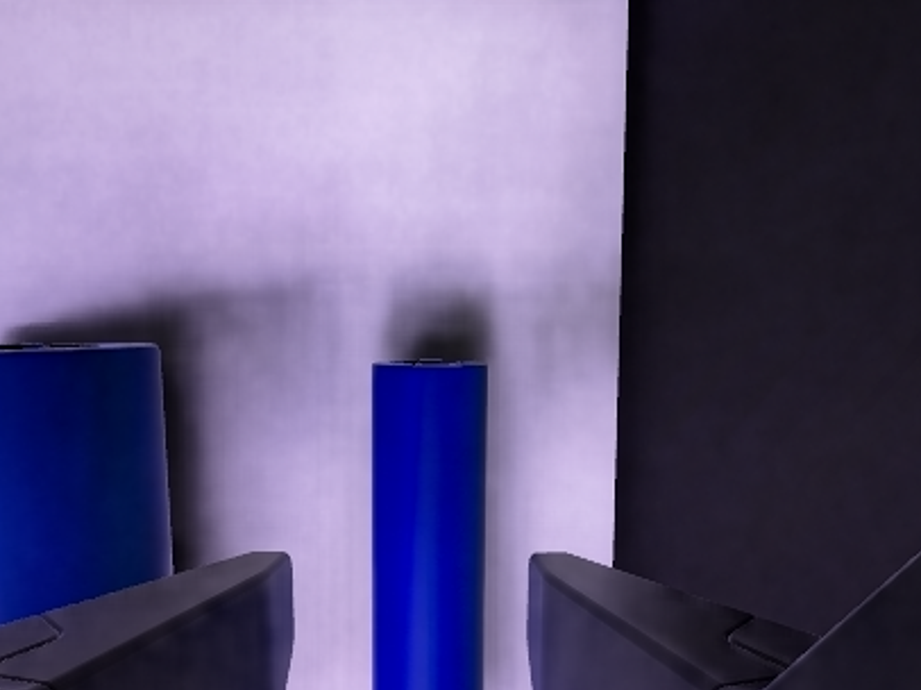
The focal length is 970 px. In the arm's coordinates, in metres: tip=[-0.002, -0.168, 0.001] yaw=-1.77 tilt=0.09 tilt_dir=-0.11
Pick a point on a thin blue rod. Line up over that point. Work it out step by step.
Thin blue rod: at (434, 566)
Going straight down, the gripper lands at: (414, 572)
Gap right in the image ≈ 0.002 m
Gap up in the image ≈ 0.000 m
Image right, in the arm's axes = (cos(yaw), sin(yaw)) = (cos(-1.77), sin(-1.77)) = (-0.198, -0.980)
Image up, in the arm's axes = (-sin(yaw), cos(yaw)) = (0.980, -0.198)
Move = gap right * image right + gap up * image up = 0.002 * (-0.198, -0.980) + 0.000 * (0.980, -0.198) = (0.000, -0.002) m
Target = tip + move = (-0.002, -0.168) + (0.000, -0.002) = (-0.002, -0.170) m
Distance to move = sqrt(0.000^2 + (-0.002)^2) = 0.002 m
Lined up before moving (within 0.02 m)? 0.002 < 0.02, so yes
